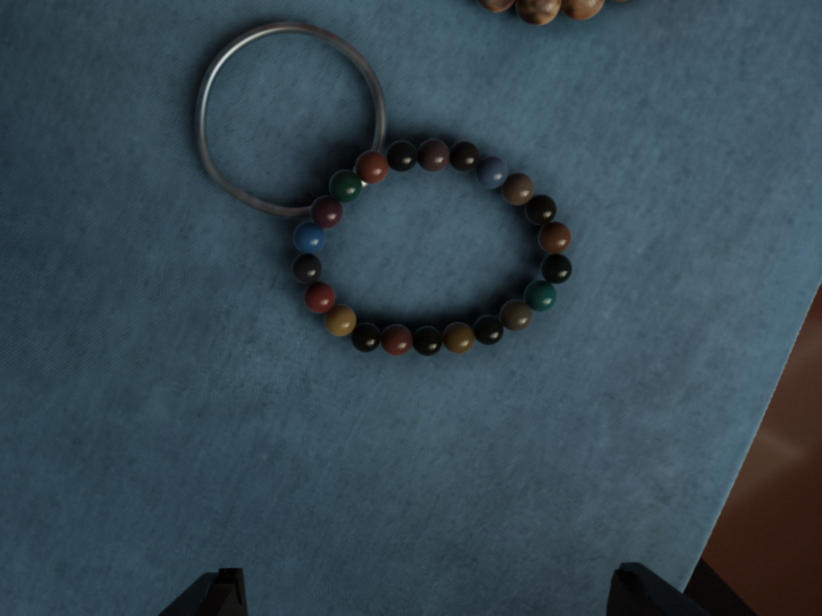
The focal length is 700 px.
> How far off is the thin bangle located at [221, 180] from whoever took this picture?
approximately 181mm
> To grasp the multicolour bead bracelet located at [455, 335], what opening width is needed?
approximately 69mm
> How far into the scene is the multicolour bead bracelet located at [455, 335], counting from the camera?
approximately 181mm
